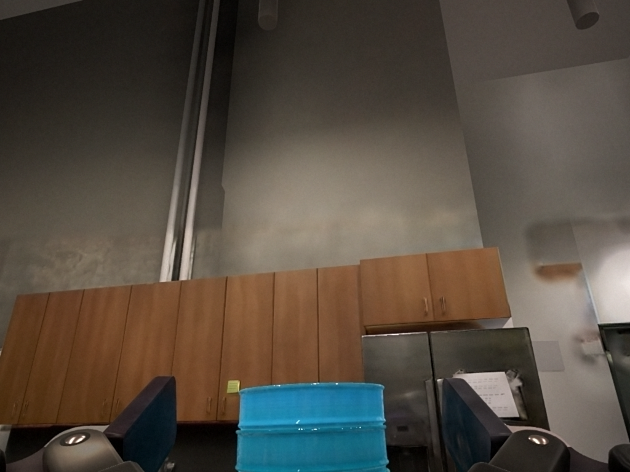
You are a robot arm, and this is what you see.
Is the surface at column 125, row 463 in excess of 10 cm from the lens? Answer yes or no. No
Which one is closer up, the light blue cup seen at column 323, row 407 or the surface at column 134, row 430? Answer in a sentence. Between the light blue cup seen at column 323, row 407 and the surface at column 134, row 430, the one that comes first in depth is the surface at column 134, row 430.
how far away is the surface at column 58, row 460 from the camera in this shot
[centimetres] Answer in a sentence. The camera sees the surface at column 58, row 460 at a depth of 8.6 cm.
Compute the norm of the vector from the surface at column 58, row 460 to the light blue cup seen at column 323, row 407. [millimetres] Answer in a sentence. Between the surface at column 58, row 460 and the light blue cup seen at column 323, row 407, the distance is 117 mm.
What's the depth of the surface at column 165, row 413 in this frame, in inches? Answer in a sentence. In this image, the depth of the surface at column 165, row 413 is roughly 5.1 in.
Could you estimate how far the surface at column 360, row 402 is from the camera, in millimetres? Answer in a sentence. From the lens, the surface at column 360, row 402 is about 192 mm away.
